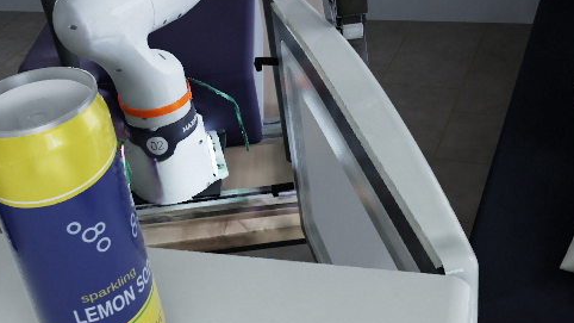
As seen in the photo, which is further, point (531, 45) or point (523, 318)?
point (531, 45)

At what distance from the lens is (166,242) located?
1282 mm

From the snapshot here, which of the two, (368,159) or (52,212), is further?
(368,159)

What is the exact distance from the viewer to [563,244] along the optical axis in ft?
5.236

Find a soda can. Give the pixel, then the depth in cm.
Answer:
(36, 155), 30.1 cm

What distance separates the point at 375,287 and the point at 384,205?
0.101 metres

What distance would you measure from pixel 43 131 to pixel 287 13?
451 mm

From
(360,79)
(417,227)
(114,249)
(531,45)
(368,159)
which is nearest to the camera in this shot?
(114,249)

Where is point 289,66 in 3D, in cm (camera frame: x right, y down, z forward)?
(0.3, -8.9, 73.2)

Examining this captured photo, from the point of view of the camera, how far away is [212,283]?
430mm

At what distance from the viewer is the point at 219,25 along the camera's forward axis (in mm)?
1580

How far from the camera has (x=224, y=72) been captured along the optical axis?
1410mm

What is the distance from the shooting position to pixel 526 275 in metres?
1.536

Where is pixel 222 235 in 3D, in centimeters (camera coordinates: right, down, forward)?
(-10.6, 12.0, 127.7)

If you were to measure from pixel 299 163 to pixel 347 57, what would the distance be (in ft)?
0.672

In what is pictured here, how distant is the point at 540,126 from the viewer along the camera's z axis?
1.948 meters

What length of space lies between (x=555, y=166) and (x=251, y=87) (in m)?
0.793

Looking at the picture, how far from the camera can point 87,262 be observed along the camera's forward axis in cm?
33.3
